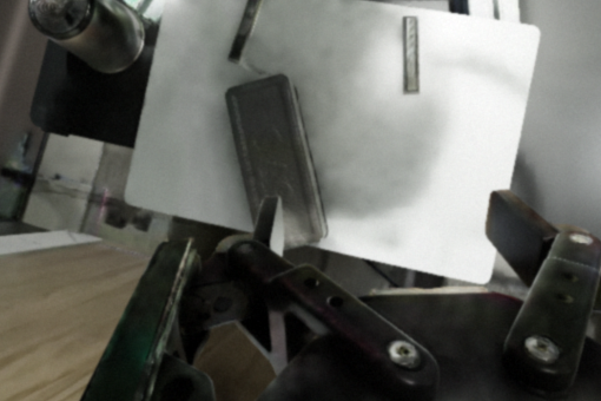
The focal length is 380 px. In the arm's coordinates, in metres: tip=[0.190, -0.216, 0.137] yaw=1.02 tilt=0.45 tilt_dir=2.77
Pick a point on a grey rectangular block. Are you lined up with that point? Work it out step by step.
Grey rectangular block: at (271, 117)
Where the gripper would land: (367, 200)
Error right in the image ~ -0.069 m
Error up in the image ~ 0.063 m
Image right, in the arm's axes = (cos(yaw), sin(yaw)) = (cos(1.02), sin(1.02)) = (0.523, 0.852)
Image up, in the arm's axes = (-sin(yaw), cos(yaw)) = (-0.852, 0.523)
Move = error right * image right + error up * image up = -0.069 * (0.523, 0.852) + 0.063 * (-0.852, 0.523) = (-0.090, -0.026) m
New position = tip + move = (0.190, -0.216) + (-0.090, -0.026) = (0.100, -0.242) m
Distance to move = sqrt((-0.090)**2 + (-0.026)**2) = 0.094 m
Lined up (within 0.02 m)? 0.094 >= 0.02, so no
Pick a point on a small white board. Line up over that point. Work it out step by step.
Small white board: at (372, 87)
Where the gripper would land: (367, 200)
Error right in the image ~ 0.007 m
Error up in the image ~ 0.089 m
Image right, in the arm's axes = (cos(yaw), sin(yaw)) = (cos(1.02), sin(1.02)) = (0.523, 0.852)
Image up, in the arm's axes = (-sin(yaw), cos(yaw)) = (-0.852, 0.523)
Move = error right * image right + error up * image up = 0.007 * (0.523, 0.852) + 0.089 * (-0.852, 0.523) = (-0.072, 0.053) m
New position = tip + move = (0.190, -0.216) + (-0.072, 0.053) = (0.118, -0.163) m
Distance to move = sqrt((-0.072)**2 + 0.053**2) = 0.089 m
Lined up already (within 0.02 m)? 0.089 >= 0.02, so no
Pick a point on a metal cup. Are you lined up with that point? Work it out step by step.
Metal cup: at (100, 18)
Where the gripper would land: (367, 200)
Error right in the image ~ -0.220 m
Error up in the image ~ 0.161 m
Image right, in the arm's axes = (cos(yaw), sin(yaw)) = (cos(1.02), sin(1.02)) = (0.523, 0.852)
Image up, in the arm's axes = (-sin(yaw), cos(yaw)) = (-0.852, 0.523)
Move = error right * image right + error up * image up = -0.220 * (0.523, 0.852) + 0.161 * (-0.852, 0.523) = (-0.252, -0.103) m
New position = tip + move = (0.190, -0.216) + (-0.252, -0.103) = (-0.062, -0.319) m
Distance to move = sqrt((-0.252)**2 + (-0.103)**2) = 0.272 m
Lined up (within 0.02 m)? 0.272 >= 0.02, so no
